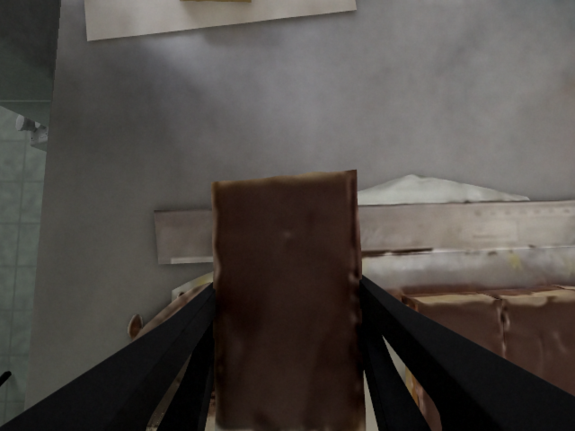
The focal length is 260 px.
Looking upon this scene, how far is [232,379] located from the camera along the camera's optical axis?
9.6 centimetres

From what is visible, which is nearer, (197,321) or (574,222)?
(197,321)

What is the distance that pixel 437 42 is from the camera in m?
0.200

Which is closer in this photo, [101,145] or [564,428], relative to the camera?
[564,428]

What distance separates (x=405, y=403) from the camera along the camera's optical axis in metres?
0.081

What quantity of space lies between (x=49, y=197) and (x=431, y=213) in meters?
0.276

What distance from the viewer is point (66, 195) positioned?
0.638 feet

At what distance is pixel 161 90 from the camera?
20.0 centimetres

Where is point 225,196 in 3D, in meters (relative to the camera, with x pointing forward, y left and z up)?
(0.100, 0.024, 0.007)

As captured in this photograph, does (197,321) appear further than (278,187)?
No

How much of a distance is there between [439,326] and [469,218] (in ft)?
0.506

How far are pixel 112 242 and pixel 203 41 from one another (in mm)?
165

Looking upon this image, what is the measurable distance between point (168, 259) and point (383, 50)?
22.2 centimetres

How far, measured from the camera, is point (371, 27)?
20.2 cm

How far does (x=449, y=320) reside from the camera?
0.158m

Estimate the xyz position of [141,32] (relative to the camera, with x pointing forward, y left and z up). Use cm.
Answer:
(20.1, 11.0, 13.8)

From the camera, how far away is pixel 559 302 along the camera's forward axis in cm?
15.9
